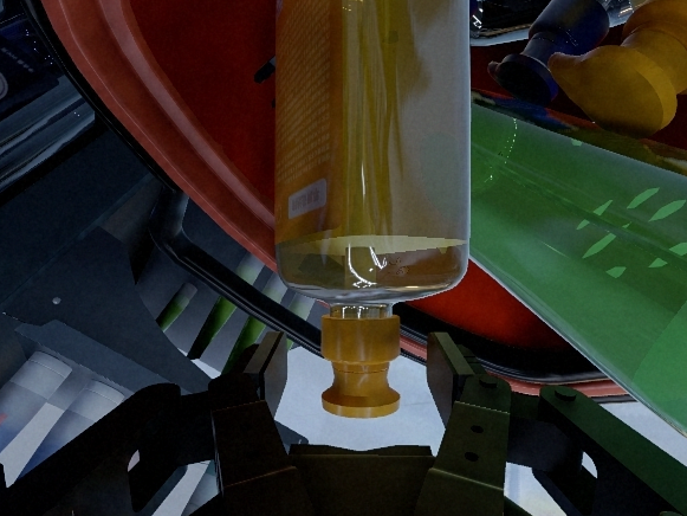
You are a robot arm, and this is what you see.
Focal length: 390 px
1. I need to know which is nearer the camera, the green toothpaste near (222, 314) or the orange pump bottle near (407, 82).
I'd say the orange pump bottle.
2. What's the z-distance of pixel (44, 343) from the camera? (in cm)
Roughly 31.7 centimeters.
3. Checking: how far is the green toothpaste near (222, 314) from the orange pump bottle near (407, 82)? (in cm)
roughly 43.1 centimeters
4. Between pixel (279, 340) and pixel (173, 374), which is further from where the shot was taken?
Pixel (173, 374), by depth.
